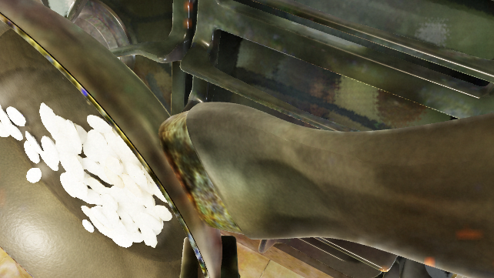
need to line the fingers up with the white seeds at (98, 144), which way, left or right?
The answer is left.

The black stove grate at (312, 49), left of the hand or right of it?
Right for the black stove grate at (312, 49).

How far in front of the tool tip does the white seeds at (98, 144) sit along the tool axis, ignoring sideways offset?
42 mm or so.

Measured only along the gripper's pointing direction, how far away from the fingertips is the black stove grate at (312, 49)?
144 mm.

